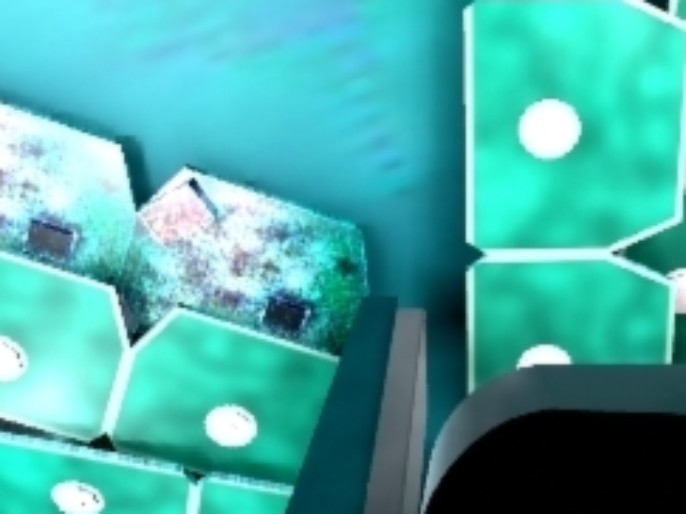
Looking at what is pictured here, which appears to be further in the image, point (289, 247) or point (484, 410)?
point (289, 247)

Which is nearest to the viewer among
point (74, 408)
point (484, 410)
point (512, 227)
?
point (484, 410)

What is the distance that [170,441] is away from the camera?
0.12 metres

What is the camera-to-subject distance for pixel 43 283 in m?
0.11

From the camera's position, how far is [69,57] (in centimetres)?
10.8

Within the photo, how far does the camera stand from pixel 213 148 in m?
0.11

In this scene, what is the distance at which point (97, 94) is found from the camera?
109mm

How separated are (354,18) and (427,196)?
0.076 ft

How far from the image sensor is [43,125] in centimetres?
10.9

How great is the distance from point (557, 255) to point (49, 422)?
2.68 inches

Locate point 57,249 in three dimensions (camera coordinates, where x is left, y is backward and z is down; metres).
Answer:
(0.033, -0.116, -0.001)

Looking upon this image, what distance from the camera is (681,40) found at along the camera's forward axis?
0.297ft

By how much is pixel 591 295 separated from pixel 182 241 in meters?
0.05

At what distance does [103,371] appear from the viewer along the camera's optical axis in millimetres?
120

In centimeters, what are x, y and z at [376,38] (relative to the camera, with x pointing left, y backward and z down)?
(-0.4, -10.2, -2.5)

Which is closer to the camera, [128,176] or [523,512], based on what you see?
[523,512]

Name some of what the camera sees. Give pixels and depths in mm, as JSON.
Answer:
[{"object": "green board", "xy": [63, 484], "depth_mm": 125}]
